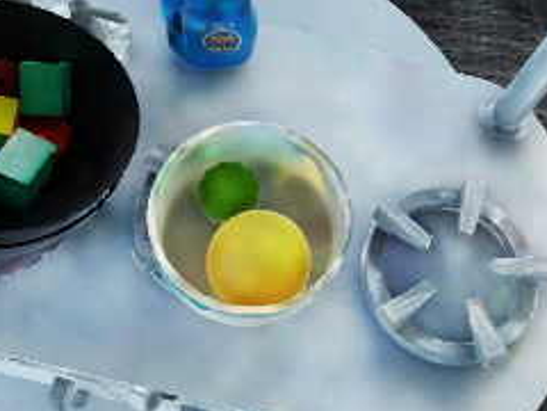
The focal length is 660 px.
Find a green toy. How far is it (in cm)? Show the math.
Position in the image: (229, 179)
Edges: (198, 203), (256, 178)
Span in the image = sqrt((256 - 198)^2 + (203 - 178)^2) = 63 px
Physical span: about 4.1 cm
Depth = focal length * physical span / span in the image = 660 * 4.1 / 63 = 43.0 cm
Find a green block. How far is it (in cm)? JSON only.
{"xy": [19, 170], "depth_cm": 40.8}
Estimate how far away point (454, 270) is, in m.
0.492
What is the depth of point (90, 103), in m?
0.472
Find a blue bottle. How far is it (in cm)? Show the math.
Position in the image: (197, 12)
Edges: (159, 11), (257, 11)
Span in the image = 257 - 159 = 98 px
Physical span: about 7.0 cm
Depth = focal length * physical span / span in the image = 660 * 7.0 / 98 = 47.1 cm
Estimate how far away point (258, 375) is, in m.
0.442
